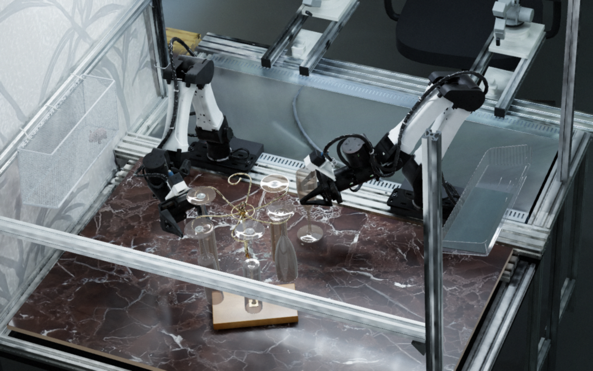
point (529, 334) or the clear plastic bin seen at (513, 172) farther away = point (529, 334)
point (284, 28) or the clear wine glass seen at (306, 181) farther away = point (284, 28)
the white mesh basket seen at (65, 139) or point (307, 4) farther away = point (307, 4)
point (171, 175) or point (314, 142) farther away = point (314, 142)
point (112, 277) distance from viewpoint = 392 centimetres
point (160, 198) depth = 382 centimetres
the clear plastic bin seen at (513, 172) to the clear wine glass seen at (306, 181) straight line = 53 centimetres
